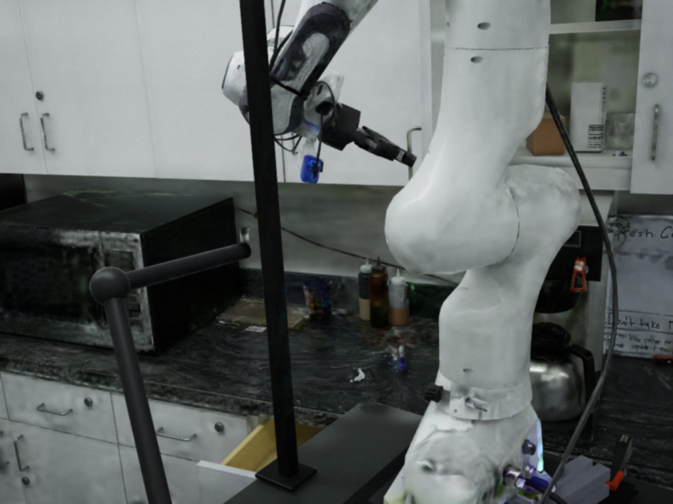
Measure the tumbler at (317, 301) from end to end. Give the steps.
True size ~ 13.5 cm
Edges: (317, 278), (317, 322)
Size in the image = 322 - 278 = 44 px
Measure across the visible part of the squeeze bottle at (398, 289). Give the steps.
True size ~ 16.4 cm
Edges: (398, 269), (399, 326)
Size in the image = sqrt((399 - 398)**2 + (326 - 269)**2) = 57 px
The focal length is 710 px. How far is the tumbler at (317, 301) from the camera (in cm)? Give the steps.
Distance from the camera = focal length * true size / size in the image = 710 * 13.5 / 44 = 217.8 cm
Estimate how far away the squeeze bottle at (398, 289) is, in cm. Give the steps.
Distance from the camera = focal length * true size / size in the image = 710 * 16.4 / 57 = 204.3 cm
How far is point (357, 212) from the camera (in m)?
2.083
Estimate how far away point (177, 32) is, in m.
1.778
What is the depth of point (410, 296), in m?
2.067
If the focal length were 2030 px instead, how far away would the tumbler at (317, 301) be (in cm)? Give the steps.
Distance from the camera = focal length * true size / size in the image = 2030 * 13.5 / 44 = 622.8 cm
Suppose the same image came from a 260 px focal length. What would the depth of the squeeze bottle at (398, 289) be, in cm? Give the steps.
Distance from the camera = focal length * true size / size in the image = 260 * 16.4 / 57 = 74.8 cm
